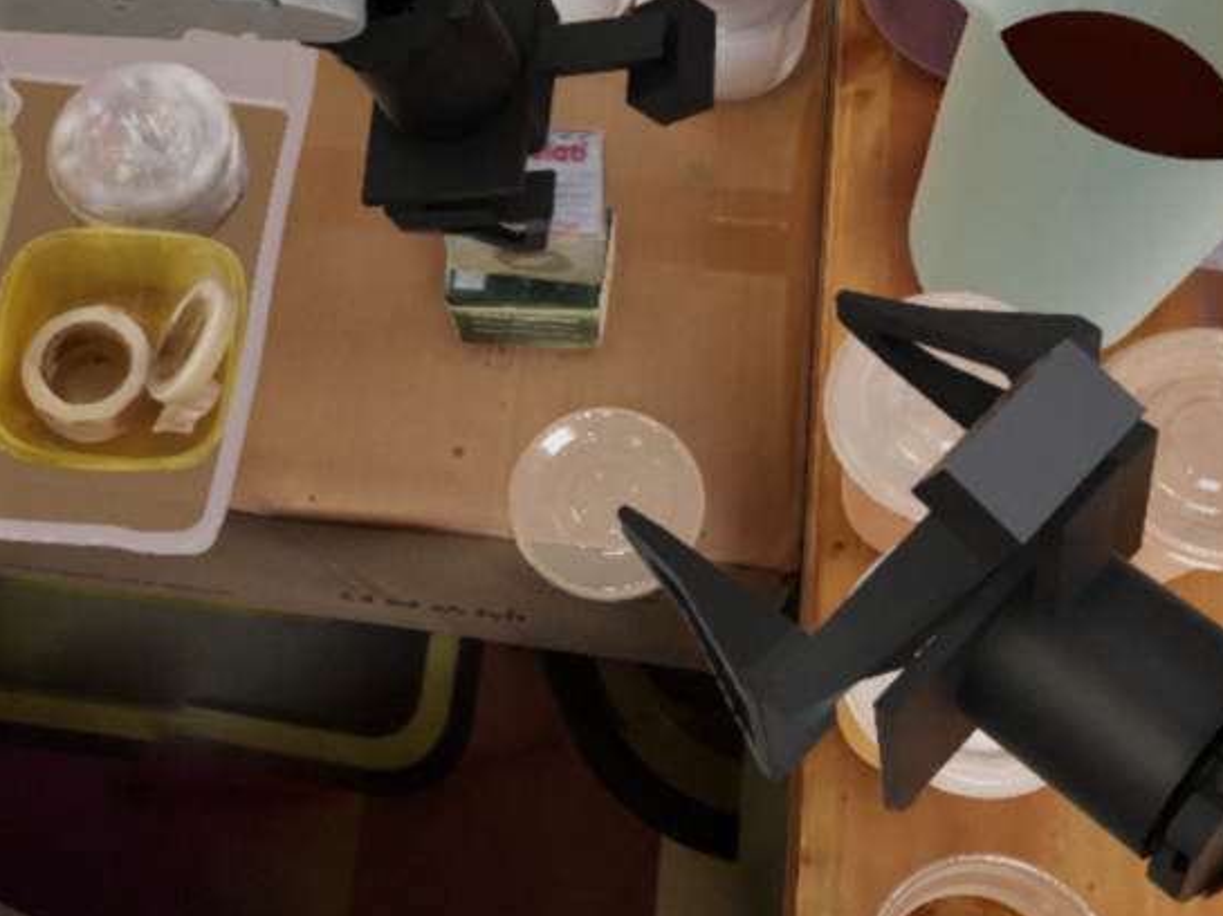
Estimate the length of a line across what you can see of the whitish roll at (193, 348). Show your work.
Real size ≈ 7.6 cm
Endpoints: (177, 432), (206, 281)
Apparent size = sqrt((206 - 177)^2 + (432 - 281)^2) = 154 px
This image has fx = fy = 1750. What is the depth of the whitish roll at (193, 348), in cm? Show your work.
Distance = focal length * real size / apparent size = 1750 * 7.6 / 154 = 86.4 cm
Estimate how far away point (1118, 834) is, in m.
0.414
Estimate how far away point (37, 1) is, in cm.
55.8
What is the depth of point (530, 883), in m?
1.036
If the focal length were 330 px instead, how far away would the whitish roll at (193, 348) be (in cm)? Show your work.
Distance = focal length * real size / apparent size = 330 * 7.6 / 154 = 16.3 cm
